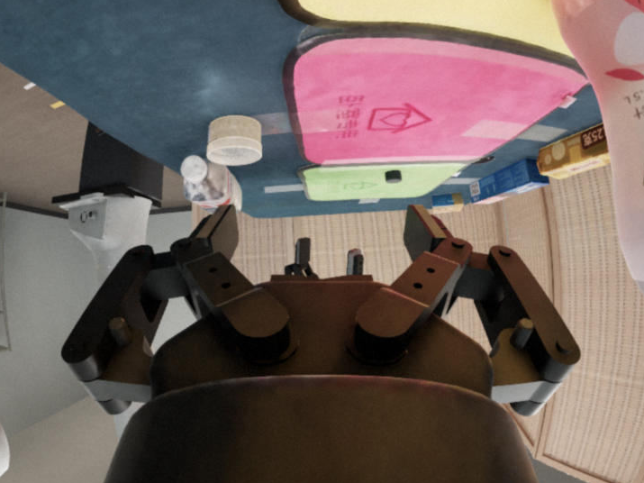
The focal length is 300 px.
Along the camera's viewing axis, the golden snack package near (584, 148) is 29.5 centimeters out.
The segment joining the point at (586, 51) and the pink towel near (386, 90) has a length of 18.1 centimeters.
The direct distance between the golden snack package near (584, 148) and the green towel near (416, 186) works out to 38.0 centimeters.
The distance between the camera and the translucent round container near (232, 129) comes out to 27.7 centimeters.
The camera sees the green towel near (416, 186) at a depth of 64.2 centimeters.
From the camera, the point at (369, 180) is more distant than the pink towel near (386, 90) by 32.2 centimeters.
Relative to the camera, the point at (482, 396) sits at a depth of 3.2 centimeters.
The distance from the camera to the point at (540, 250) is 92.8 centimeters.
